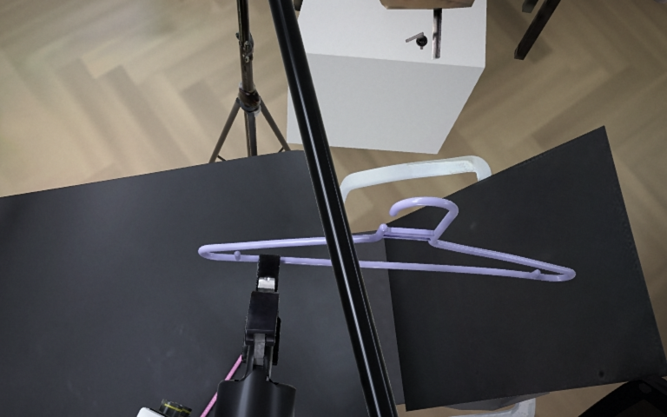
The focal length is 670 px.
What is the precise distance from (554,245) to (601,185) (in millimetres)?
141

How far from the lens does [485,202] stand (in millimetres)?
1399

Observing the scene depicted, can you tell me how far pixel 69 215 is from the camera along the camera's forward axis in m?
1.305

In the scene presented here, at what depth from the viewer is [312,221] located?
4.398 feet

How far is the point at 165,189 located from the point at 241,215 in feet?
0.532

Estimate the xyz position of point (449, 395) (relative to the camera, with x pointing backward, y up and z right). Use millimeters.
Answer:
(-1414, -397, 246)

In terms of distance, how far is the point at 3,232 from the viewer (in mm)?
1283

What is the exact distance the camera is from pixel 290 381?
123.1 cm

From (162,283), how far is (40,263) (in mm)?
234

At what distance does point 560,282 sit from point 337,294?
0.418 meters

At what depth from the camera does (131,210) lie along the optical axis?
1.318 m

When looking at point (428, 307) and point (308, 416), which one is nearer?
point (308, 416)

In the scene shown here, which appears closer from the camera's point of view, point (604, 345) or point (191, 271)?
point (604, 345)

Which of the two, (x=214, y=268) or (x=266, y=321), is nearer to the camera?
(x=266, y=321)

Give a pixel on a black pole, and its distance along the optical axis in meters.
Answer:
(320,157), 0.563 meters

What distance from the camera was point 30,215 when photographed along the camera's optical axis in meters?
1.299

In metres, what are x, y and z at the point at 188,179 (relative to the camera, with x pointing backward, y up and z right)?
(-1.350, 0.059, -0.294)

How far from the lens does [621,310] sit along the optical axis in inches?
44.72

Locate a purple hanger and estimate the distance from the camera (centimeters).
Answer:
[429,201], 50.8 centimeters
